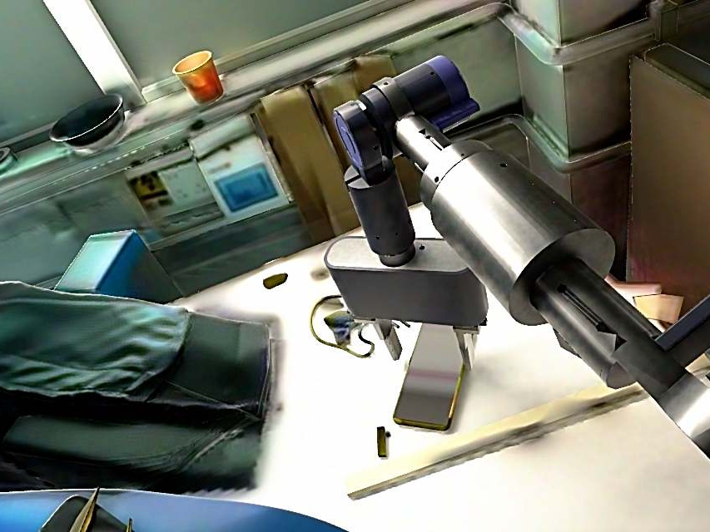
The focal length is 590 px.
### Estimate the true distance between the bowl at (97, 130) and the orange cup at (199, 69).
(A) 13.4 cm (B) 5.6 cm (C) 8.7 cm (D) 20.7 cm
D

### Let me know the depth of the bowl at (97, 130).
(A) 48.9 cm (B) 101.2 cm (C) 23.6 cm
B

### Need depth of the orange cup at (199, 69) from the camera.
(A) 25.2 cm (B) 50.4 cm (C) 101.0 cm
C

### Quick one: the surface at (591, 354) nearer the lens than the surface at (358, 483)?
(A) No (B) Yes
B

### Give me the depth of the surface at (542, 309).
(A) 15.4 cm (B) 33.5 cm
B

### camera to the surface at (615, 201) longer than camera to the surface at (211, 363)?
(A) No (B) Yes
B

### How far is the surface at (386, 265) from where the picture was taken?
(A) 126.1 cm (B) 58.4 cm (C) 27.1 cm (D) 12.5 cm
B

